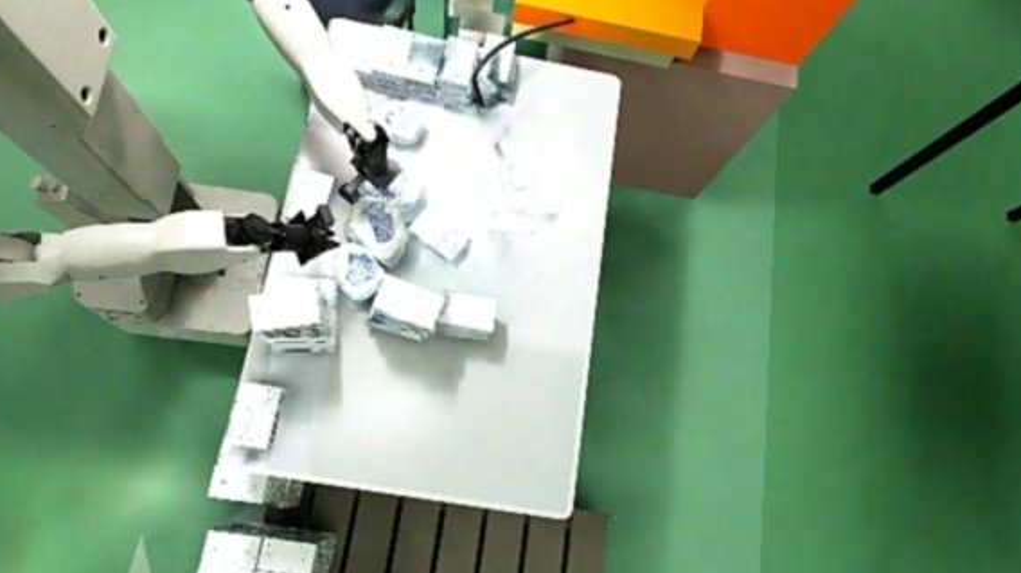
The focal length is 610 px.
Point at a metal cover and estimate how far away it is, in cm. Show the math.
Location: (259, 396)
Edges: (249, 446), (262, 386)
Apparent span = sqrt((262 - 249)**2 + (446 - 386)**2) = 61 px
True span ~ 13.5 cm
Distance from the camera = focal length * true span / apparent span = 610 * 13.5 / 61 = 135.0 cm
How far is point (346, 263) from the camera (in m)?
1.437
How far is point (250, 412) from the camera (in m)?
1.345
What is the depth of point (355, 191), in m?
1.349
